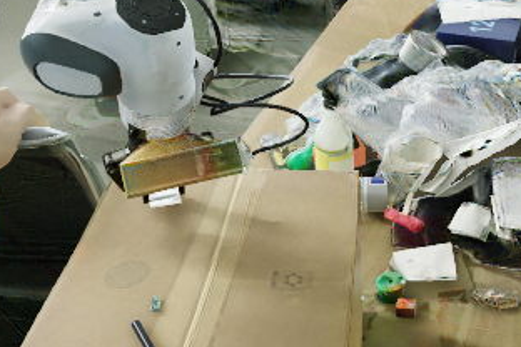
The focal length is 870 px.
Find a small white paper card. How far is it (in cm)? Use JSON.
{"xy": [406, 264], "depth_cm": 138.8}
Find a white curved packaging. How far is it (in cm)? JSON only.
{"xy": [455, 152], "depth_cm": 155.1}
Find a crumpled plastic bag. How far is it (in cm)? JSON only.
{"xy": [460, 114], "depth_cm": 162.9}
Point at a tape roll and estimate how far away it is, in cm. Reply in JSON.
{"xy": [414, 59], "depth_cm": 172.2}
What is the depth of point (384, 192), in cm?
150.9
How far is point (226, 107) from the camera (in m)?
0.97
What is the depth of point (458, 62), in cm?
181.2
